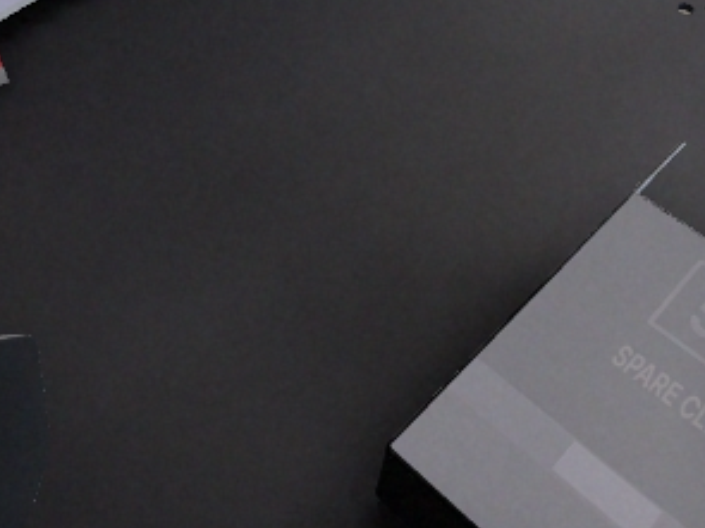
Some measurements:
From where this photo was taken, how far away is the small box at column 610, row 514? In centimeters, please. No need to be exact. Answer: Somewhere near 11 cm.
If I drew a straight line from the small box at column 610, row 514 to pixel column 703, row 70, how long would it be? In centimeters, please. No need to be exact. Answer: About 13 cm apart.
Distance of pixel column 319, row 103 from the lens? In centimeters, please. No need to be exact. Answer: It's 18 cm away.
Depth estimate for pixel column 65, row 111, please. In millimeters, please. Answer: That's 179 mm.
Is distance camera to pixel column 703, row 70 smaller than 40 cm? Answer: yep
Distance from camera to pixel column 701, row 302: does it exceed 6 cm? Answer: yep
